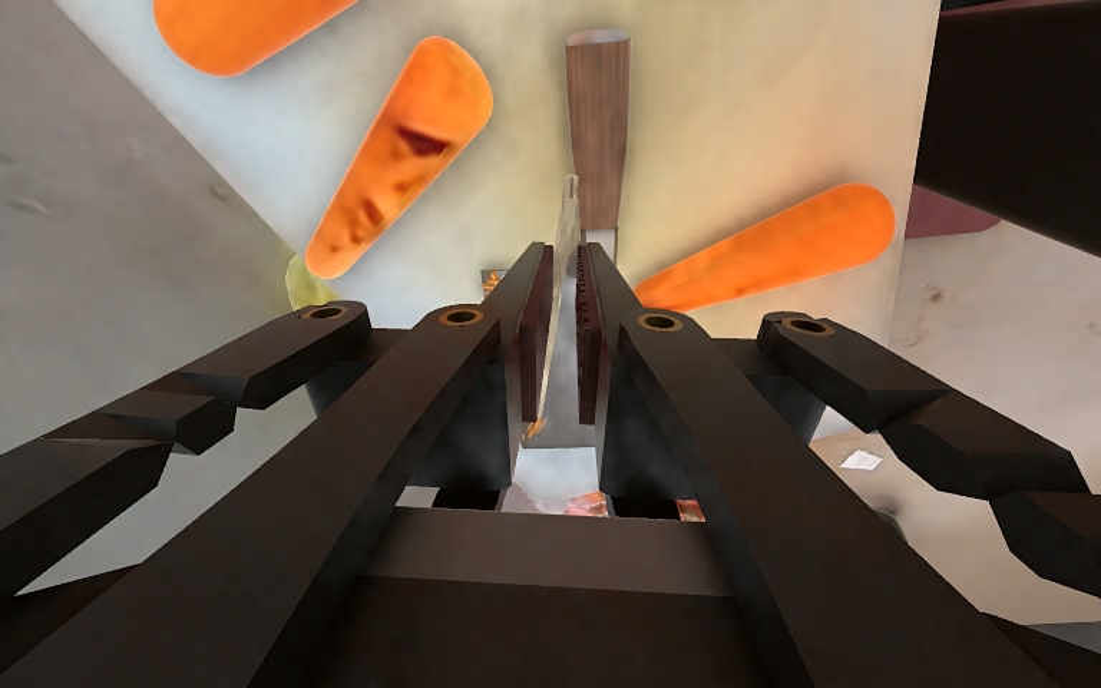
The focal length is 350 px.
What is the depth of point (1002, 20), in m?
0.320
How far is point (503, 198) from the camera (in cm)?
20.6
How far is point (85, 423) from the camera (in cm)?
2.9
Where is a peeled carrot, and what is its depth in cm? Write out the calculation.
Pixel: (728, 270)
Endpoints: (755, 225), (776, 289)
Size in the image = sqrt((776 - 755)^2 + (289 - 225)^2) = 67 px
Actual size ≈ 3.9 cm
Distance = focal length * actual size / size in the image = 350 * 3.9 / 67 = 20.4 cm
